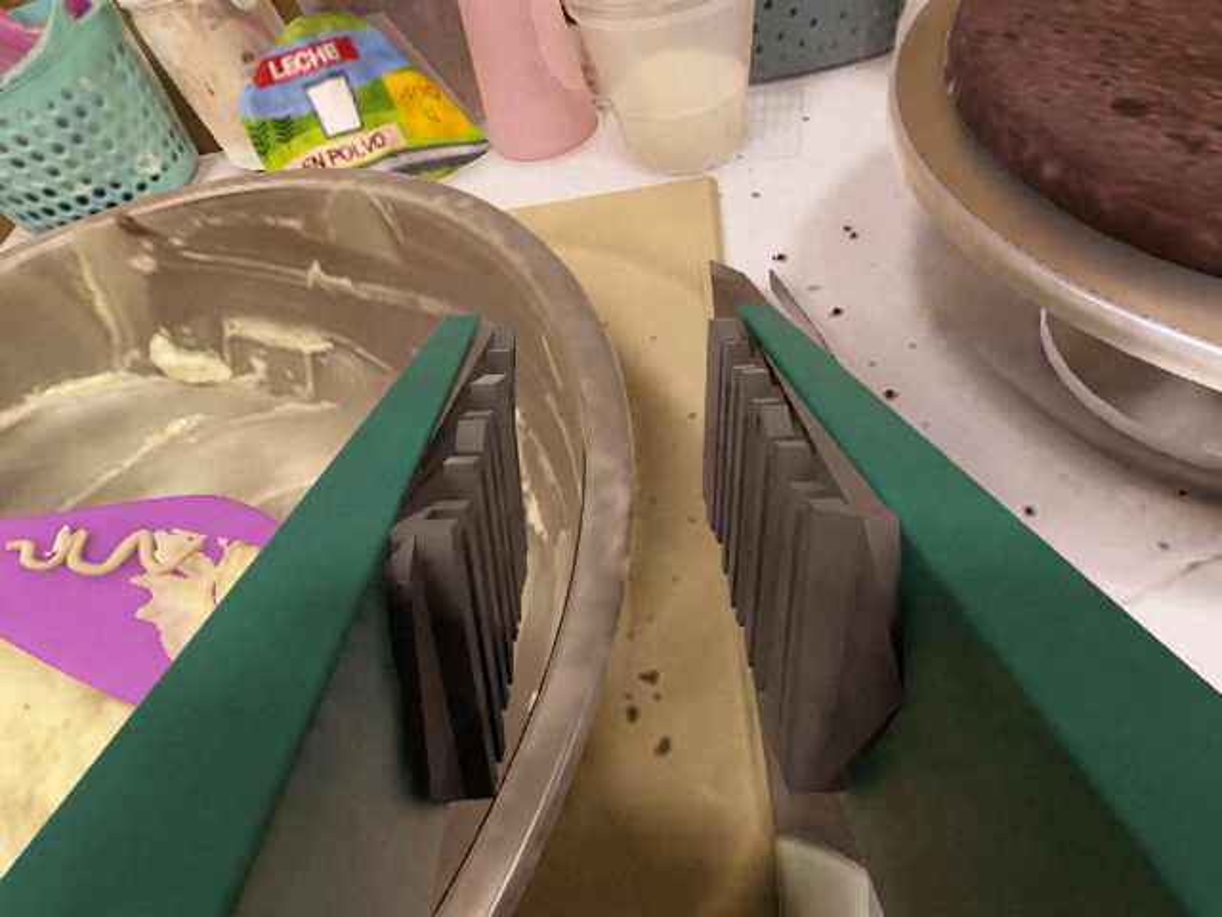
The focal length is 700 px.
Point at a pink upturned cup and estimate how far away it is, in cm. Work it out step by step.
Location: (503, 33)
Opposite edges: (479, 85), (578, 61)
Span in the image = √((578 - 479)² + (85 - 61)²) = 102 px
Real span ≈ 6.8 cm
Depth = focal length · real span / span in the image = 700 · 6.8 / 102 = 46.7 cm
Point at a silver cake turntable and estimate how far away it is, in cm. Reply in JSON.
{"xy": [1096, 316], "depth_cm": 17.4}
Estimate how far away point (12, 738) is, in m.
0.263
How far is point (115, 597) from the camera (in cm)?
27.6
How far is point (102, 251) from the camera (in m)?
0.293
